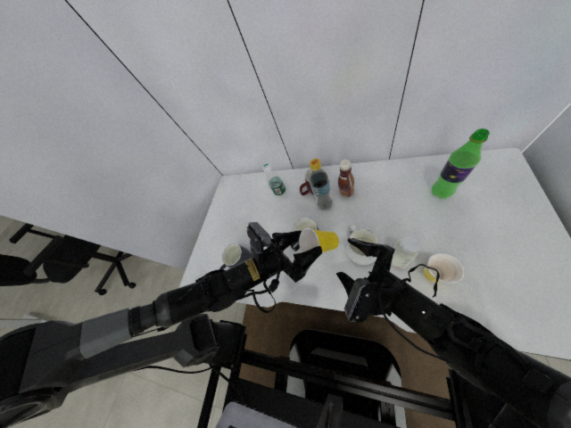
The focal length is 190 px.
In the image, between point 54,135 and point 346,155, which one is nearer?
point 54,135

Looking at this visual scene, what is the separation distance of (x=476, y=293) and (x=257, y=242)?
1.898ft

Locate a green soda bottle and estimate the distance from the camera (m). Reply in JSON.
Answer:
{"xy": [464, 156], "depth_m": 0.468}

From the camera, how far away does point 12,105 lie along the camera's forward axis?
41.7cm

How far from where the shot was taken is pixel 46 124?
46.4 centimetres

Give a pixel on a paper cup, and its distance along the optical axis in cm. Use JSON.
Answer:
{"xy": [446, 271], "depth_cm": 50.2}

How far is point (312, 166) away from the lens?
0.531 m

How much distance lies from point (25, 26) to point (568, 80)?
1.278 metres

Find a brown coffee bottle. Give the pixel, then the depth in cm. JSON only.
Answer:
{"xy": [347, 181], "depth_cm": 64.4}

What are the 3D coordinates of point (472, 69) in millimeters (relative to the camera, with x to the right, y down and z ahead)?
(465, -359, 464)

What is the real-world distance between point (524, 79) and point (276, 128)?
67.4 cm

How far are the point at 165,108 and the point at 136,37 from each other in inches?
8.22

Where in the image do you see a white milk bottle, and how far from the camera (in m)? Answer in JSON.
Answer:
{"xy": [401, 258], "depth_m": 0.485}

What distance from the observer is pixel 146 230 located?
0.708 metres

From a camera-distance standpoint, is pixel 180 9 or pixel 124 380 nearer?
pixel 180 9

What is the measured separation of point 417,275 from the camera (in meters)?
0.535

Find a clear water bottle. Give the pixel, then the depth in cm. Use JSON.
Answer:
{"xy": [271, 178], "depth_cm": 71.5}

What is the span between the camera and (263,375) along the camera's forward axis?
43.86 inches

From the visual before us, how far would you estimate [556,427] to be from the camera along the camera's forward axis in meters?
0.161

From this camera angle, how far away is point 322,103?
0.596 meters

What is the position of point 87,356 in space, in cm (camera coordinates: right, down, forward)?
(-27.3, 19.6, 25.7)

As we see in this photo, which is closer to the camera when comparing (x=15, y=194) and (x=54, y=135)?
(x=15, y=194)
